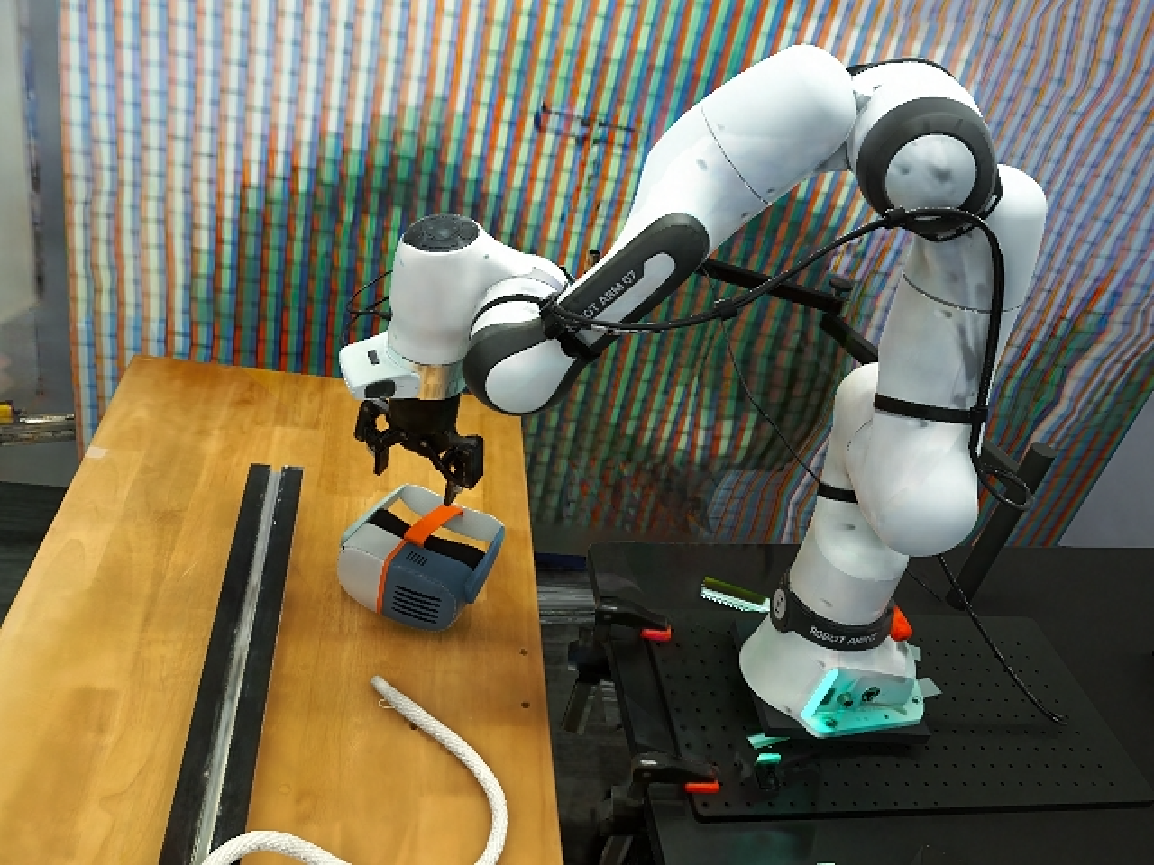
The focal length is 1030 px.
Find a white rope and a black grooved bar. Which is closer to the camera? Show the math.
White rope: pixel (482, 773), depth ≈ 107.4 cm
Black grooved bar: pixel (210, 784), depth ≈ 96.4 cm
Depths: 96.4 < 107.4
Closer: black grooved bar
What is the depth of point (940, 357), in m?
0.938
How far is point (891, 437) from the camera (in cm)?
97.4
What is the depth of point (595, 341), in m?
0.922
